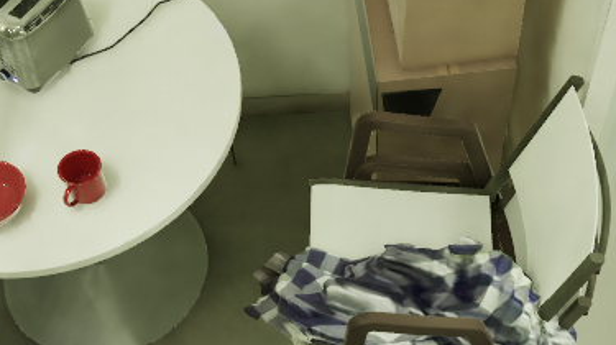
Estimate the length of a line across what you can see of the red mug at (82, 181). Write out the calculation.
Real size ≈ 11.8 cm
Edge pixels: (76, 149), (87, 205)
Size in pixels = √((87 - 76)² + (205 - 149)²) = 57 px
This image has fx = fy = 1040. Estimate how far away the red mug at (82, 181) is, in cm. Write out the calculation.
Distance from the camera = focal length · real size / size in pixels = 1040 · 11.8 / 57 = 215.3 cm
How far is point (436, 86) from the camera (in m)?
2.366
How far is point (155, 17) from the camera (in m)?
2.484
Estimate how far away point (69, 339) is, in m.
2.856
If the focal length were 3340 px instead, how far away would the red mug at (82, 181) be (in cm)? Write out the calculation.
Distance from the camera = focal length · real size / size in pixels = 3340 · 11.8 / 57 = 691.4 cm
